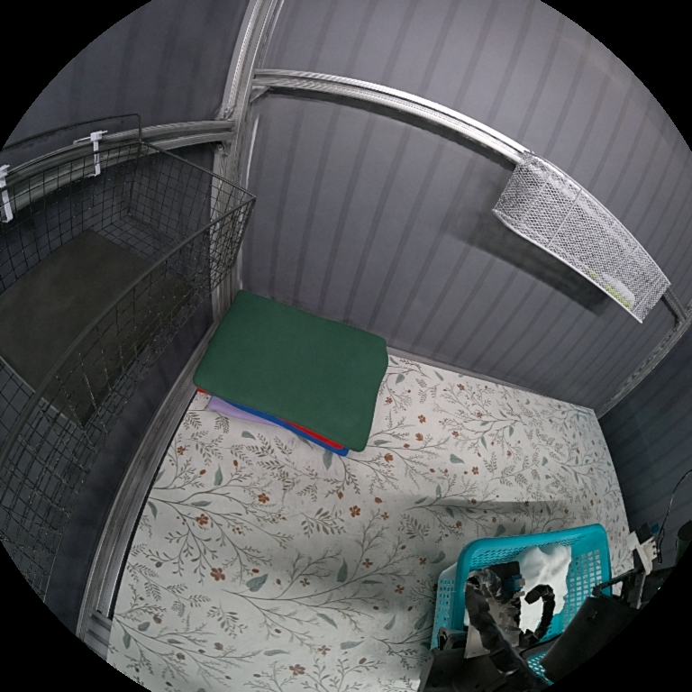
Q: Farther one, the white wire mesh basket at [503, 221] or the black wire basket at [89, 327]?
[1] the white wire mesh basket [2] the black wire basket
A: 1
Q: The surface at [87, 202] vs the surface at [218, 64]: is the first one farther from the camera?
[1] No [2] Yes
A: 1
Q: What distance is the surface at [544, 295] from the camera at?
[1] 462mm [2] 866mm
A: 1
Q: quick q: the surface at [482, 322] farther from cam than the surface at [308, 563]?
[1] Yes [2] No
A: 1
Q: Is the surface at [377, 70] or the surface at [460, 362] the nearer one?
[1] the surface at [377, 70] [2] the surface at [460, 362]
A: 1
